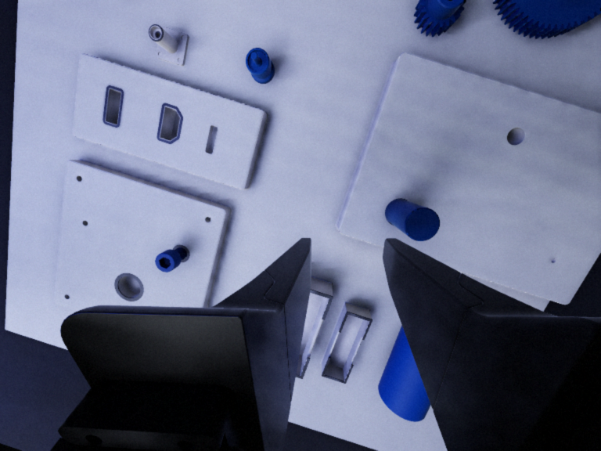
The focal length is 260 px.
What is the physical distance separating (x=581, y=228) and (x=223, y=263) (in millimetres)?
223

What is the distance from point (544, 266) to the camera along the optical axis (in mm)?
154

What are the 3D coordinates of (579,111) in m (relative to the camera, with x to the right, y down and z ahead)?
(0.148, -0.060, 0.135)

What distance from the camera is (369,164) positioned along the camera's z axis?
149mm

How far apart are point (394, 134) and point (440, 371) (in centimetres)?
12.0

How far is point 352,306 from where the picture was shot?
18.1 centimetres

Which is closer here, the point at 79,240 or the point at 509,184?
the point at 509,184

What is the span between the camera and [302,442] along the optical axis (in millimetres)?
222

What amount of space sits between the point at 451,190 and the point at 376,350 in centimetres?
12.4

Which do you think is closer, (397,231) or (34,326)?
(397,231)

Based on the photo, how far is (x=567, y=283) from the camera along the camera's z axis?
155 millimetres

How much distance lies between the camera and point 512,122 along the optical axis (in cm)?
13.9

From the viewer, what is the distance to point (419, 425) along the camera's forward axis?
201 millimetres

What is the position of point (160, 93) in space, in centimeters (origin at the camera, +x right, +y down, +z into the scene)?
(-8.4, -8.0, 15.4)

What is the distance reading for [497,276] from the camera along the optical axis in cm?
15.8

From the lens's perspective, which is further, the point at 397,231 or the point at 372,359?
the point at 372,359

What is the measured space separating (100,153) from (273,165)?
119mm

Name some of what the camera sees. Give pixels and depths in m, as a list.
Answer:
- blue stepped cylinder [257,68]: 0.143 m
- blue gear [440,22]: 0.134 m
- blue small bolt [174,258]: 0.158 m
